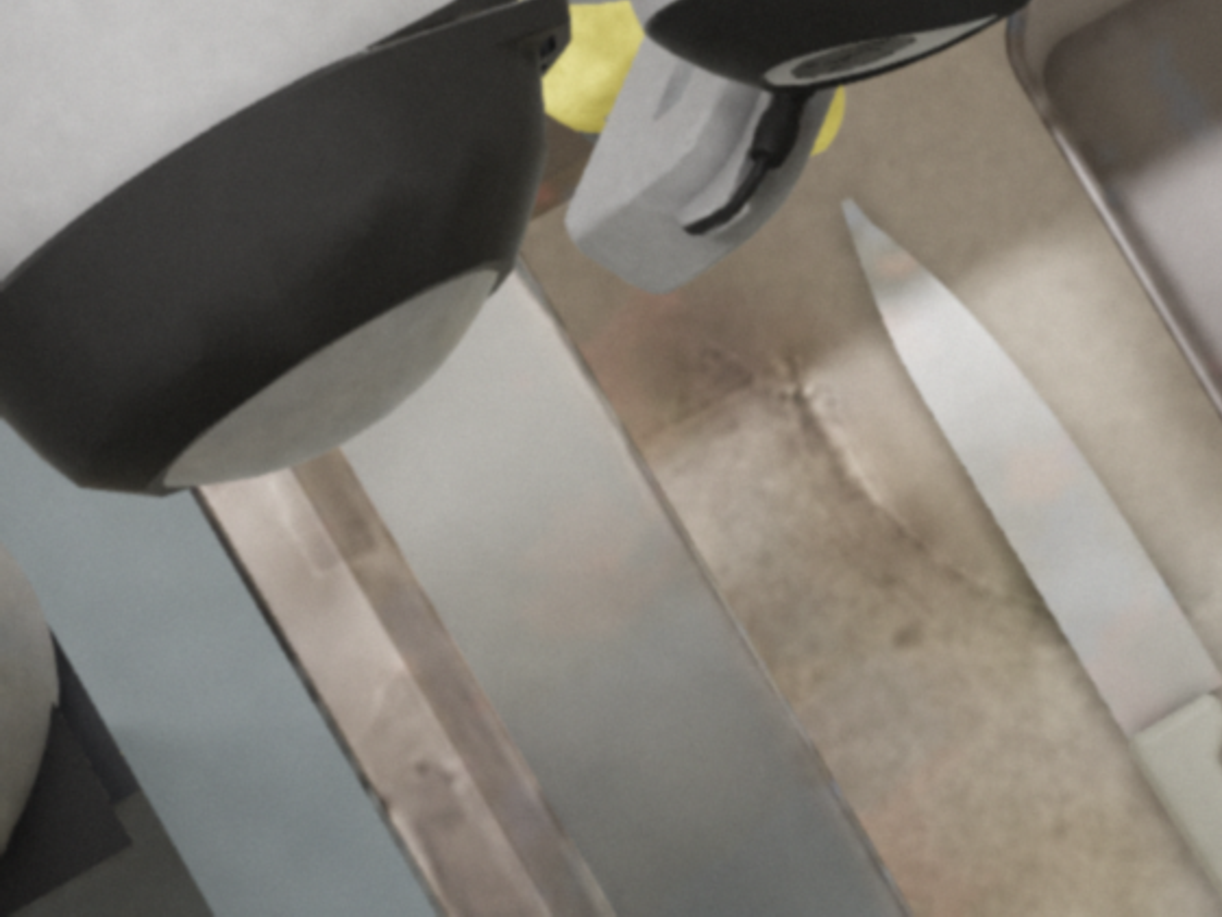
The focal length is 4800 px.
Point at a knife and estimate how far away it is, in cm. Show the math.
Location: (1138, 615)
Edges: (1034, 584), (1130, 528)
Apparent span = sqrt((1130 - 1034)**2 + (584 - 528)**2) = 111 px
Actual span ~ 4.1 cm
Depth = focal length * actual span / apparent span = 4800 * 4.1 / 111 = 177.3 cm
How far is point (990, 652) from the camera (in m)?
1.766
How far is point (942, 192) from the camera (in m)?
1.801
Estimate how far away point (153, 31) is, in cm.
77.2
